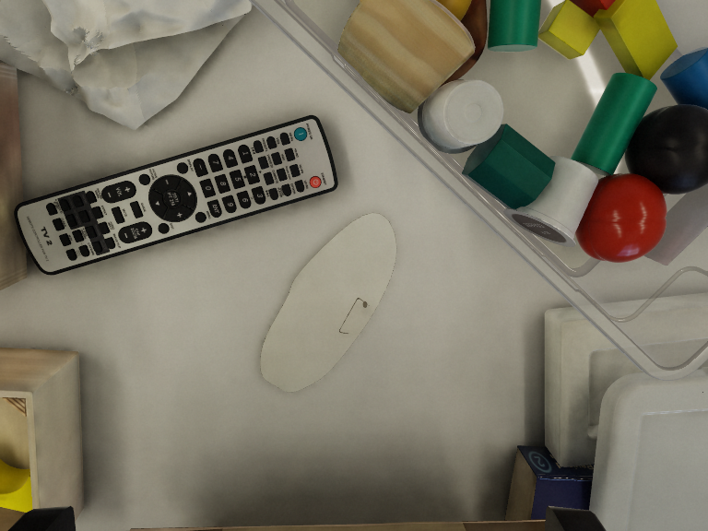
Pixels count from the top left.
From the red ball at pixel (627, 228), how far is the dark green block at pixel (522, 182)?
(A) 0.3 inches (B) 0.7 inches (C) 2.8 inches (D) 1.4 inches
C
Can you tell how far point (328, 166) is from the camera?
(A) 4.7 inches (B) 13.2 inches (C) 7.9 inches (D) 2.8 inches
B
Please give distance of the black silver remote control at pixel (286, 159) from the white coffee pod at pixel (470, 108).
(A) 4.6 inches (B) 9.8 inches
A
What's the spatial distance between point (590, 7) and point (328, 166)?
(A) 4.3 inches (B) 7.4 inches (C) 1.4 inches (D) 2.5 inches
B
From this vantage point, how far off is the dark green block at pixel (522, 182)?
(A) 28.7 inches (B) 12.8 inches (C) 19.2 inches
B
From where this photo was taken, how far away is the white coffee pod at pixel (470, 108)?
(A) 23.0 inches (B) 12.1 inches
B
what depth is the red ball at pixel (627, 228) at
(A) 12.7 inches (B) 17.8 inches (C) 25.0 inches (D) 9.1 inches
A
